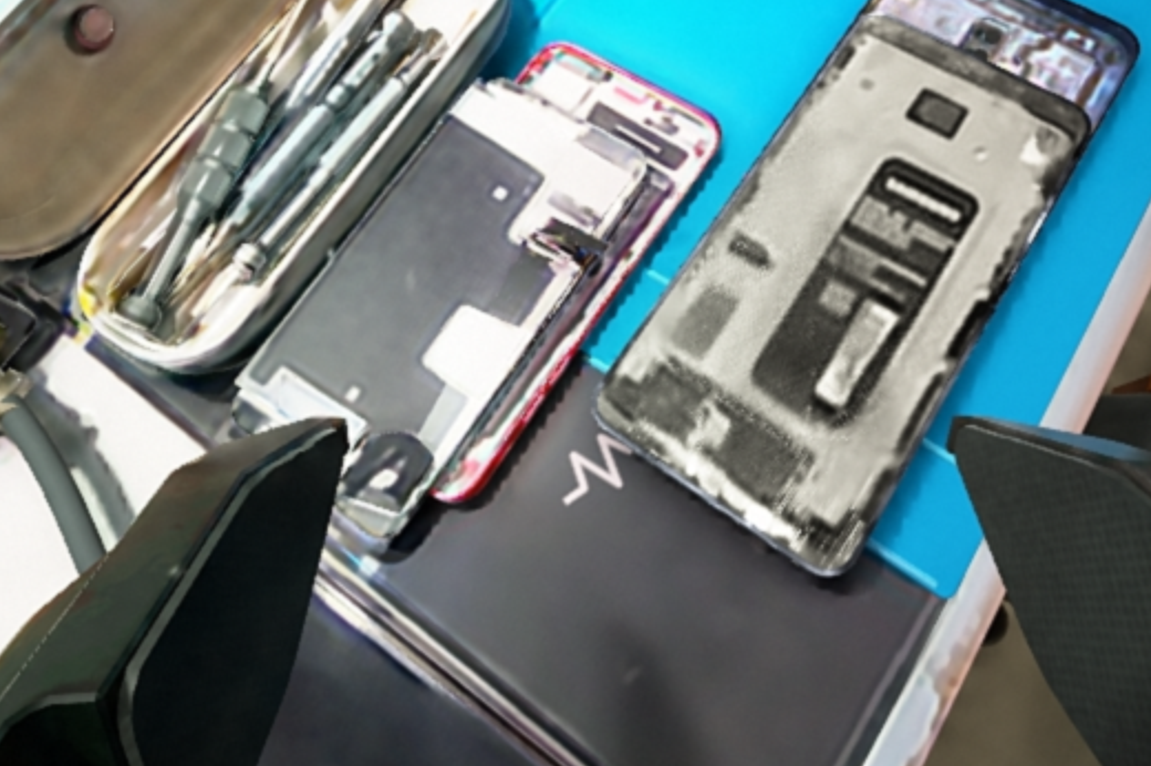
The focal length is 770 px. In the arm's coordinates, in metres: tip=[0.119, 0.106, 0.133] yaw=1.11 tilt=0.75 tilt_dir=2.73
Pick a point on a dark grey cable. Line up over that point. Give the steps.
Dark grey cable: pixel (52, 459)
Where the gripper would land: (637, 495)
Gap right in the picture ≈ -0.147 m
Gap up in the picture ≈ 0.006 m
Picture right, in the arm's axes = (cos(yaw), sin(yaw)) = (cos(1.11), sin(1.11)) = (0.445, 0.896)
Picture up, in the arm's axes = (-sin(yaw), cos(yaw)) = (-0.896, 0.445)
Move = gap right * picture right + gap up * picture up = -0.147 * (0.445, 0.896) + 0.006 * (-0.896, 0.445) = (-0.071, -0.129) m
Goal = tip + move = (0.119, 0.106) + (-0.071, -0.129) = (0.048, -0.023) m
Length of the move = sqrt((-0.071)^2 + (-0.129)^2) = 0.147 m
Lined up to begin with (within 0.02 m)? 0.147 >= 0.02, so no
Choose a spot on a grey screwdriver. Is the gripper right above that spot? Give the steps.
Grey screwdriver: pixel (193, 209)
Where the gripper would land: (637, 495)
Gap right in the picture ≈ -0.124 m
Gap up in the picture ≈ 0.076 m
Picture right, in the arm's axes = (cos(yaw), sin(yaw)) = (cos(1.11), sin(1.11)) = (0.445, 0.896)
Picture up, in the arm's axes = (-sin(yaw), cos(yaw)) = (-0.896, 0.445)
Move = gap right * picture right + gap up * picture up = -0.124 * (0.445, 0.896) + 0.076 * (-0.896, 0.445) = (-0.123, -0.077) m
Goal = tip + move = (0.119, 0.106) + (-0.123, -0.077) = (-0.004, 0.029) m
Length of the move = sqrt((-0.123)^2 + (-0.077)^2) = 0.145 m
Lined up (within 0.02 m)? 0.145 >= 0.02, so no
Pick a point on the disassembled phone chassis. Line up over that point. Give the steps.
Disassembled phone chassis: pixel (944, 218)
Where the gripper would land: (637, 495)
Gap right in the picture ≈ 0.086 m
Gap up in the picture ≈ 0.074 m
Picture right, in the arm's axes = (cos(yaw), sin(yaw)) = (cos(1.11), sin(1.11)) = (0.445, 0.896)
Picture up, in the arm's axes = (-sin(yaw), cos(yaw)) = (-0.896, 0.445)
Move = gap right * picture right + gap up * picture up = 0.086 * (0.445, 0.896) + 0.074 * (-0.896, 0.445) = (-0.028, 0.110) m
Goal = tip + move = (0.119, 0.106) + (-0.028, 0.110) = (0.091, 0.216) m
Length of the move = sqrt((-0.028)^2 + 0.110^2) = 0.114 m
Lined up to begin with (within 0.02 m)? 0.114 >= 0.02, so no
